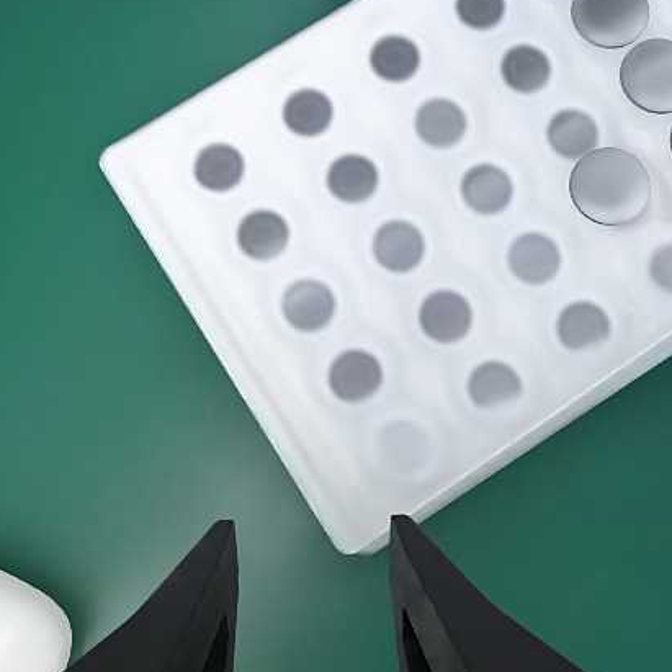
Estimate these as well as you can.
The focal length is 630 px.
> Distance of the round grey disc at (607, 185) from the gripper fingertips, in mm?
113
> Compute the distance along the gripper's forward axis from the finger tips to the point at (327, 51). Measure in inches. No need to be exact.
3
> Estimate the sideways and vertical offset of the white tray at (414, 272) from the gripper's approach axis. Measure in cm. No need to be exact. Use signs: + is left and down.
-3, -3
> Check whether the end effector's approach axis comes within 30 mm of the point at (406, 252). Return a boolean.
false
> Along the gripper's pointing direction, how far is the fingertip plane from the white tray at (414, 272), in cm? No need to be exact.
6
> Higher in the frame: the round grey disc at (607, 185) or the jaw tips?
the round grey disc at (607, 185)
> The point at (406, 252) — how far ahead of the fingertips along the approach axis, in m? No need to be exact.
0.06
